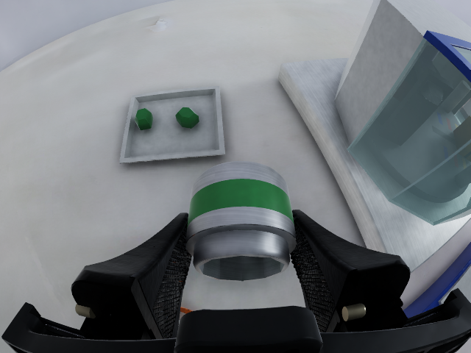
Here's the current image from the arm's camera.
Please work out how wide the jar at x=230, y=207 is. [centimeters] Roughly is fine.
5 centimeters
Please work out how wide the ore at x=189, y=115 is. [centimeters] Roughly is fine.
2 centimeters
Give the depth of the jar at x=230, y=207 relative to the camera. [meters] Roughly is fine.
0.09 meters
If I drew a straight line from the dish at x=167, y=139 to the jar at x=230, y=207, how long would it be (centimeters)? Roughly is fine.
12 centimeters
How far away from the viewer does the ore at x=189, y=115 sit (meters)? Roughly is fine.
0.18 meters
